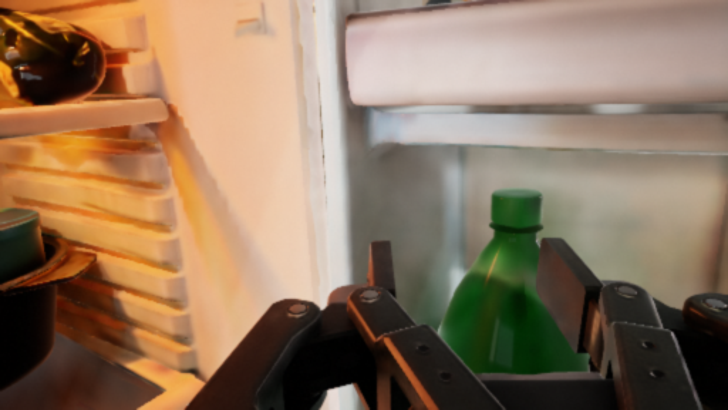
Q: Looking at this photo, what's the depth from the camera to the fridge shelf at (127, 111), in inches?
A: Depth: 16.5 inches.
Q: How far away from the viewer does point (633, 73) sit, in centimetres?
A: 17.3 centimetres.
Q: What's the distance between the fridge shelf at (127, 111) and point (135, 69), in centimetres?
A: Around 6.5 centimetres.
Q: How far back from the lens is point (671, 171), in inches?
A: Its depth is about 11.5 inches.
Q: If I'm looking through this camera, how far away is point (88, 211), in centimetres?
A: I'd estimate 57.9 centimetres.
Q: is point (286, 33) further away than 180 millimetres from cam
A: Yep
